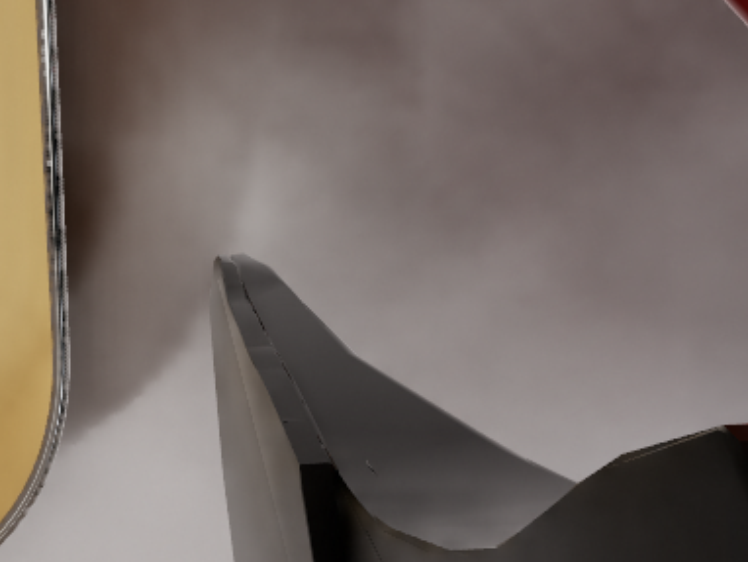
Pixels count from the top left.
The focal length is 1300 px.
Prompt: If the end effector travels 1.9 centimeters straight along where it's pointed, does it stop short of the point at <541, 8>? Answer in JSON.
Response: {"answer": true}

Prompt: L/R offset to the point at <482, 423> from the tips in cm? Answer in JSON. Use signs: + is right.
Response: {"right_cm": 5.7}

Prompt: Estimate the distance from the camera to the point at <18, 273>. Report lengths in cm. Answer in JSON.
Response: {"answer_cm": 19.7}

